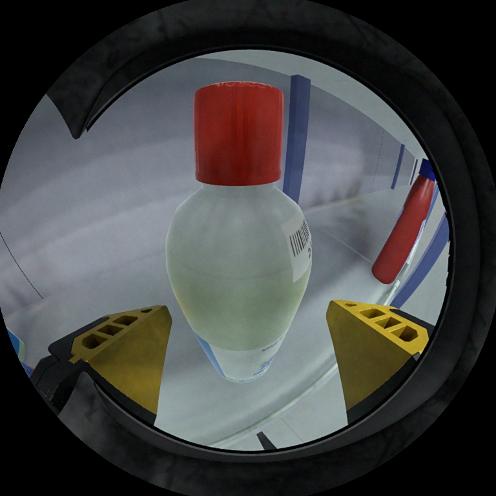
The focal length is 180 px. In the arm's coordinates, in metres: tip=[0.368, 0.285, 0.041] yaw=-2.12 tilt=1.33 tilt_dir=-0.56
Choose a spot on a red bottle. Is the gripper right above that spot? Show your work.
Red bottle: at (403, 241)
Where the gripper would land: (246, 361)
Offset right in the image ≈ 0.232 m
Offset up in the image ≈ 0.100 m
Image right, in the arm's axes = (cos(yaw), sin(yaw)) = (cos(-2.12), sin(-2.12)) = (-0.522, -0.853)
Image up, in the arm's axes = (-sin(yaw), cos(yaw)) = (0.853, -0.522)
Move = offset right × image right + offset up × image up = 0.232 × (-0.522, -0.853) + 0.100 × (0.853, -0.522) = (-0.036, -0.250) m
Goal = tip + move = (0.368, 0.285) + (-0.036, -0.250) = (0.332, 0.035) m
Distance to move = √((-0.036)² + (-0.250)²) = 0.253 m
Lined up (within 0.02 m)? 0.253 ≥ 0.02, so no
